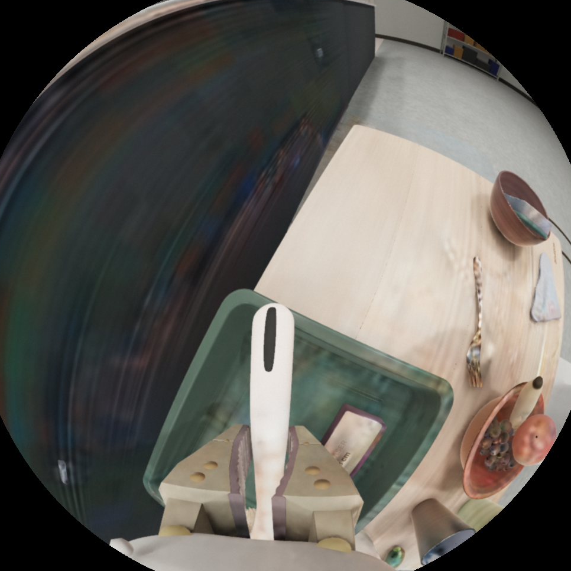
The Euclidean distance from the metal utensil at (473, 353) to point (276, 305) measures 0.28 m.
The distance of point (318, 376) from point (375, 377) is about 0.07 m.
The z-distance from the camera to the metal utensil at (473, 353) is 0.21 m.
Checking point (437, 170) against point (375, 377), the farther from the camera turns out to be point (437, 170).
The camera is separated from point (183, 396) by 0.19 m.
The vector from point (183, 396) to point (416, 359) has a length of 0.28 m.
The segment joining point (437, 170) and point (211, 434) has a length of 0.59 m.
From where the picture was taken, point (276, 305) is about 0.16 m away.
